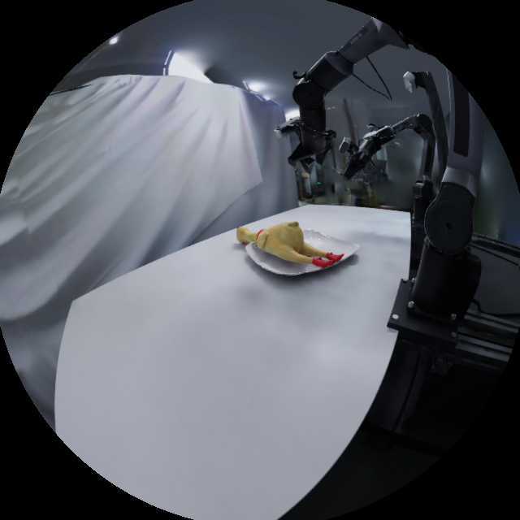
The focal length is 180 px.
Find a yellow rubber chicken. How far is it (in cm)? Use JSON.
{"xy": [277, 240], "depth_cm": 39.5}
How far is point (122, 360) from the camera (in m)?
0.191
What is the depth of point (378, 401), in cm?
46.4
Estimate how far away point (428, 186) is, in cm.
44.8
